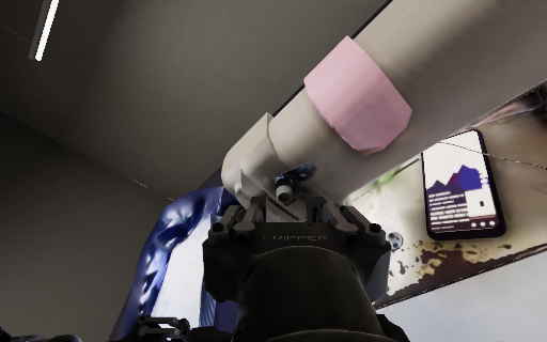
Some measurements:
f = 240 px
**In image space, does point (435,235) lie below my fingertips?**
Yes.

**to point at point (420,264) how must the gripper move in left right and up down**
Right by 177 mm / down by 111 mm.

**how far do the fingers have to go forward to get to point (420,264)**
56 mm.

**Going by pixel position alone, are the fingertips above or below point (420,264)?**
Above.

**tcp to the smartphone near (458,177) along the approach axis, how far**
91 mm.

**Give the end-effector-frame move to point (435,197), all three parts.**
Right by 211 mm / down by 33 mm / forward by 95 mm.

